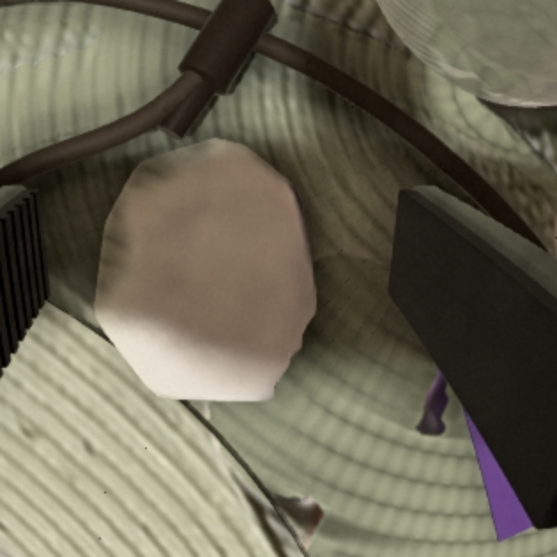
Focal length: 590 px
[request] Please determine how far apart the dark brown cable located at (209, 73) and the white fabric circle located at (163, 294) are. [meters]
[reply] 0.047
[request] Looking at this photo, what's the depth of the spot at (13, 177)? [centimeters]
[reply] 11.1
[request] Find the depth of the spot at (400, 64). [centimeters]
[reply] 13.4
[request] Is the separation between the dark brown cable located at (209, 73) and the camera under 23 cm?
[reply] yes
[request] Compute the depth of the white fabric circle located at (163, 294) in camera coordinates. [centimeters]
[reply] 11.9
